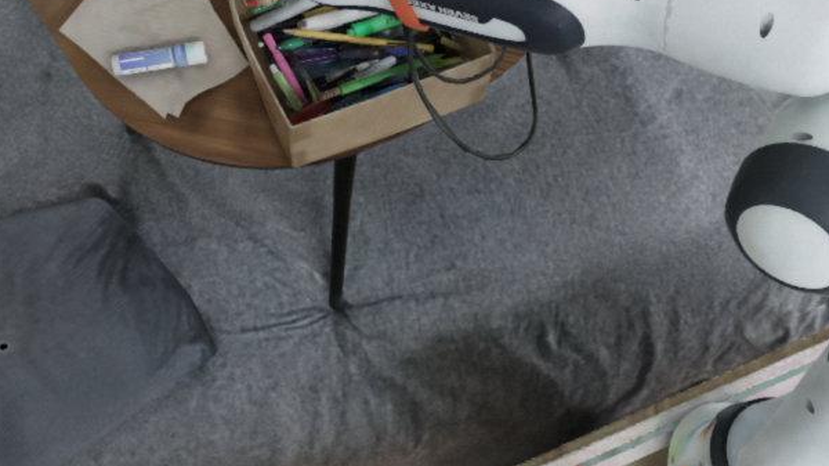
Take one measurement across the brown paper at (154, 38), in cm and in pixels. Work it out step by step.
Actual span ≈ 14.2 cm
Opposite edges: (108, 71), (208, 0)
Span in the image = √((208 − 108)² + (71 − 0)²) = 123 px
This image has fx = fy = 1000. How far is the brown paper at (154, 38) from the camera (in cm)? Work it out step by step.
Depth = focal length × actual span / span in the image = 1000 × 14.2 / 123 = 115.4 cm
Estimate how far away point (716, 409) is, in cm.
113.9
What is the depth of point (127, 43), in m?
1.134
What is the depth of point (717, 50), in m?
0.606
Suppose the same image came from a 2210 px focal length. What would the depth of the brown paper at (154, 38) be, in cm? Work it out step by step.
Depth = focal length × actual span / span in the image = 2210 × 14.2 / 123 = 255.1 cm
